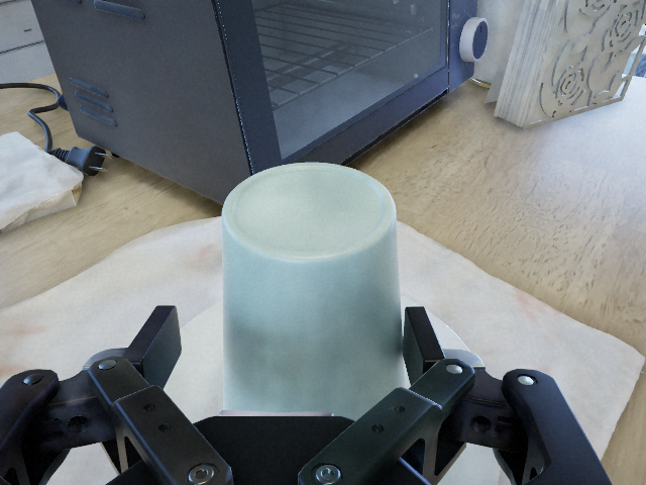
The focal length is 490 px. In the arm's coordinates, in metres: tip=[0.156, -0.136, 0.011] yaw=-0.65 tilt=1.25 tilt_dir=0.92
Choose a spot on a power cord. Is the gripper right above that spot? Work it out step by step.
Power cord: pixel (92, 154)
Where the gripper would land: (300, 411)
Gap right in the picture ≈ -0.189 m
Gap up in the picture ≈ 0.244 m
Picture right, in the arm's axes = (cos(yaw), sin(yaw)) = (cos(-0.65), sin(-0.65)) = (0.796, -0.605)
Picture up, in the arm's axes = (-sin(yaw), cos(yaw)) = (0.605, 0.796)
Move = gap right × picture right + gap up × picture up = -0.189 × (0.796, -0.605) + 0.244 × (0.605, 0.796) = (-0.003, 0.309) m
Goal = tip + move = (0.156, -0.136) + (-0.003, 0.309) = (0.153, 0.173) m
Distance to move = √((-0.003)² + 0.309²) = 0.309 m
Lined up (within 0.02 m)? 0.309 ≥ 0.02, so no
